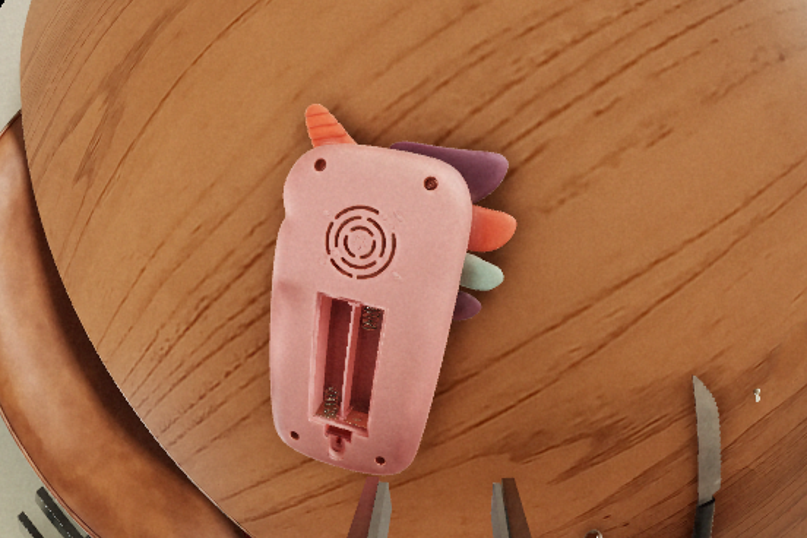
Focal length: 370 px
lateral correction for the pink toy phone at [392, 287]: Left
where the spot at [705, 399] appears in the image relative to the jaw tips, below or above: Above
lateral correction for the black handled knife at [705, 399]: Right
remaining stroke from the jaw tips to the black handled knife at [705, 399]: 3.6 cm
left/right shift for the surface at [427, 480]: 0.8 cm to the left
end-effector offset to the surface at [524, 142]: 3.0 cm to the right, 11.2 cm up and 5.2 cm forward
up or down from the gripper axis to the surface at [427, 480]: Down
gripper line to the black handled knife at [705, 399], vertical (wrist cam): 0.6 cm up
